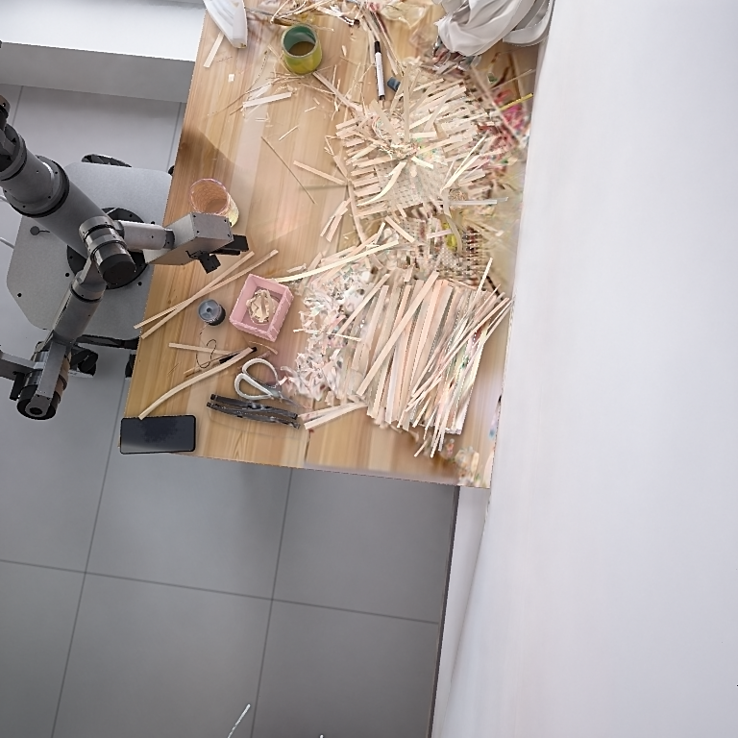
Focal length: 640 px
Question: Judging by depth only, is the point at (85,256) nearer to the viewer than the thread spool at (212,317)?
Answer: No

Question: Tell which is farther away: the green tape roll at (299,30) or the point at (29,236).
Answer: The point at (29,236)

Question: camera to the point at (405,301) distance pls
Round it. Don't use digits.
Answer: One hundred thirty-five centimetres

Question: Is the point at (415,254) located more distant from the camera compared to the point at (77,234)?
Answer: No

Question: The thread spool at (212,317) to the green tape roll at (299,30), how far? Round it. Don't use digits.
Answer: Sixty-nine centimetres

